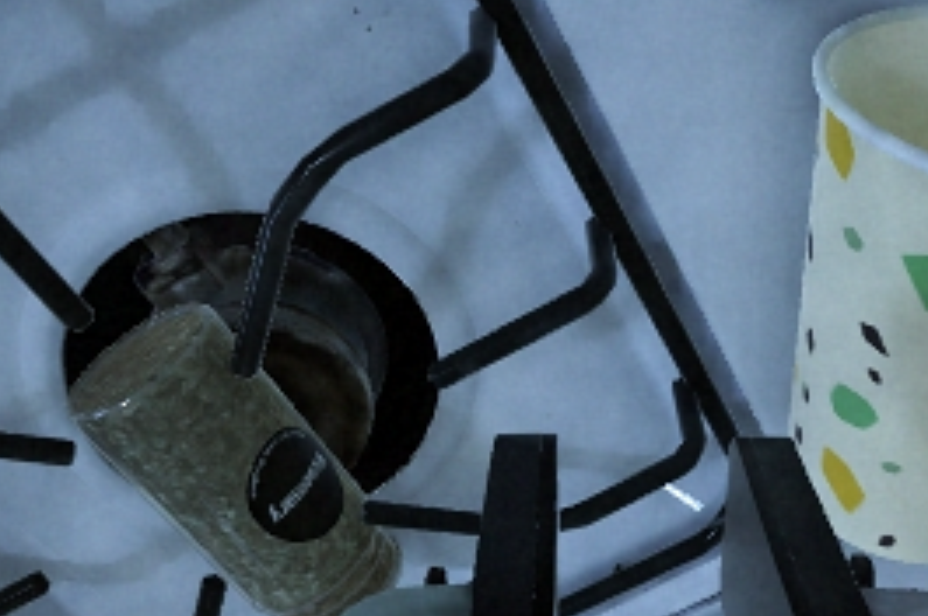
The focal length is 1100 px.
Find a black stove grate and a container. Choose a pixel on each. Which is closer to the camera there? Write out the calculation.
Black stove grate: at (271, 260), depth ≈ 23.4 cm
Container: at (274, 516), depth ≈ 26.6 cm
Compare the depths: 23.4 < 26.6
Closer: black stove grate
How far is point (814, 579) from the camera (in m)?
0.09
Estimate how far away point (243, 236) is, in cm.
34.4
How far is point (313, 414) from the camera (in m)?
0.30
